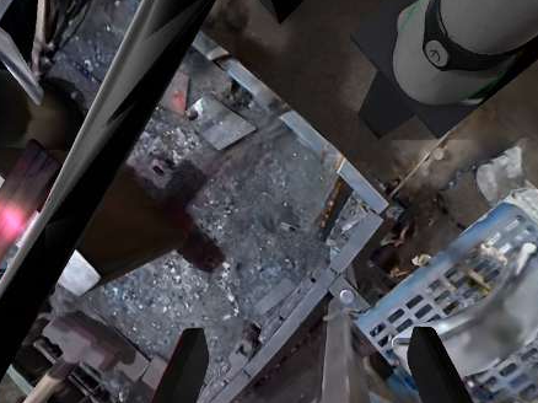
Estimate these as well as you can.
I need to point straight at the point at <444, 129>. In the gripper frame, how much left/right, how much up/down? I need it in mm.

Right 230 millimetres, then up 29 millimetres.

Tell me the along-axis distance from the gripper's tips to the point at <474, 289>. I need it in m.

0.208 metres.

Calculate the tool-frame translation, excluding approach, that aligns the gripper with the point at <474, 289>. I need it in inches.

Right 10.2 inches, then down 7.4 inches.

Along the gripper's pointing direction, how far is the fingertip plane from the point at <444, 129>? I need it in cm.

33.4 centimetres.

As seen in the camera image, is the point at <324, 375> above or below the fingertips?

Below.

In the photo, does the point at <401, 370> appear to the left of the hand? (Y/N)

N.

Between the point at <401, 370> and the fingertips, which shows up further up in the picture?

The fingertips.

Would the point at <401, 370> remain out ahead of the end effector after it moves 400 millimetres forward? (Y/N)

N.

